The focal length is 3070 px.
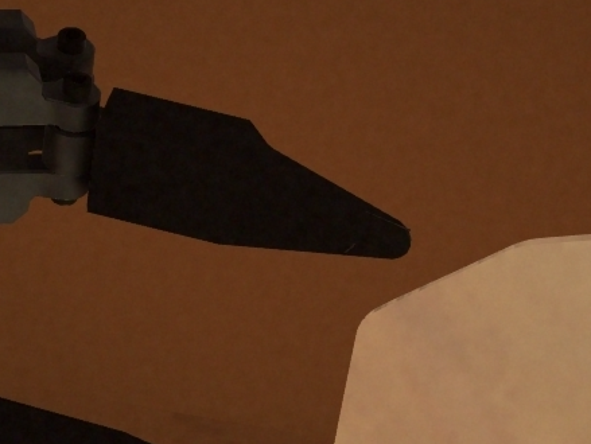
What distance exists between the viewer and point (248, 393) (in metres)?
2.127

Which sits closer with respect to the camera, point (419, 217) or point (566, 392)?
point (566, 392)

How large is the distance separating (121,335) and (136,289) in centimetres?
5.3

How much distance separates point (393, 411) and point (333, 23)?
198.5 cm

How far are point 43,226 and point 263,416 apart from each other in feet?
0.916

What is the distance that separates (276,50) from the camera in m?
2.472

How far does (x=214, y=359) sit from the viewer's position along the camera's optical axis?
7.079ft

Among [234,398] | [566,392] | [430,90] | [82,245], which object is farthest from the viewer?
[430,90]

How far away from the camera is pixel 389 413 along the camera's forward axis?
1.728 feet

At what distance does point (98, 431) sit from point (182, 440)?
159.9 centimetres

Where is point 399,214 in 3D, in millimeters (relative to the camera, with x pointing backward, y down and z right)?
(-2289, -6, 77)

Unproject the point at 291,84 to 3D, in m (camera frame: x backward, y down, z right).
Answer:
(-2.433, -0.109, -0.003)

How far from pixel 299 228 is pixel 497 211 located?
5.698 feet

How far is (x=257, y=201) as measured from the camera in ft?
1.825

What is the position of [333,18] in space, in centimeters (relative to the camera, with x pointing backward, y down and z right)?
(-250.8, -16.6, 3.1)

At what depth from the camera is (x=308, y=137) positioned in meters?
2.373

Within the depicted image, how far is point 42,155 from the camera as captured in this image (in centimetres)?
56.6

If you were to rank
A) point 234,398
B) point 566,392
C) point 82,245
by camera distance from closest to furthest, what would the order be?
point 566,392
point 234,398
point 82,245

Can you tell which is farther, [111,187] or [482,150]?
[482,150]

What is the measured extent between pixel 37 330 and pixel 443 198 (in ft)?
1.084

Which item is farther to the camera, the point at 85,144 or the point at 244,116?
the point at 244,116

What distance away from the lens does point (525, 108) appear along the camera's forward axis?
7.861 feet

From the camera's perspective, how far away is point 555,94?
2.410m
